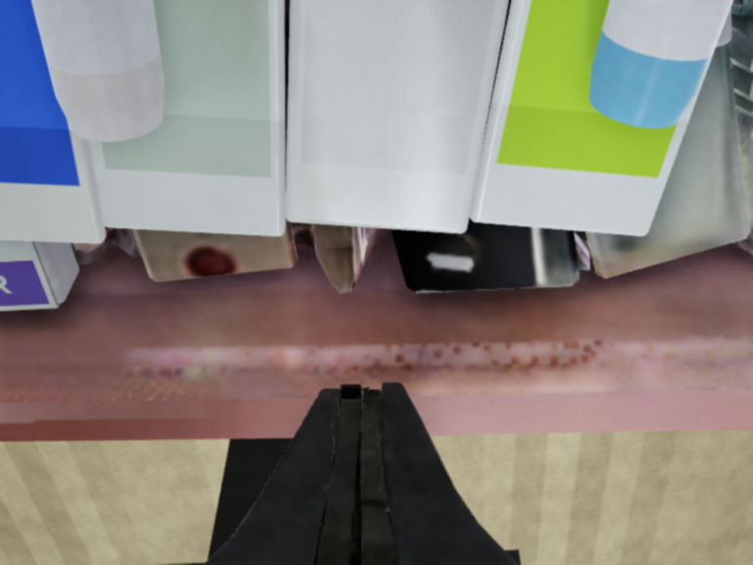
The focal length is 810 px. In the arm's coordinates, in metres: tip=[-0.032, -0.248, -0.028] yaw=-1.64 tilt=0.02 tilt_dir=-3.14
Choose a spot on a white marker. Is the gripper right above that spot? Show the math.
White marker: pixel (106, 73)
Spot straight below the gripper: (365, 246)
Error right in the picture ≈ -0.027 m
Error up in the picture ≈ 0.045 m
Picture right, in the arm's axes = (cos(yaw), sin(yaw)) = (cos(-1.64), sin(-1.64)) = (-0.069, -0.998)
Picture up, in the arm's axes = (-sin(yaw), cos(yaw)) = (0.998, -0.069)
Move = error right · picture right + error up · picture up = -0.027 · (-0.069, -0.998) + 0.045 · (0.998, -0.069) = (0.047, 0.024) m
New position = tip + move = (-0.032, -0.248) + (0.047, 0.024) = (0.015, -0.224) m
Length of the move = √(0.047² + 0.024²) = 0.053 m
Lined up (within 0.02 m)? 0.053 ≥ 0.02, so no
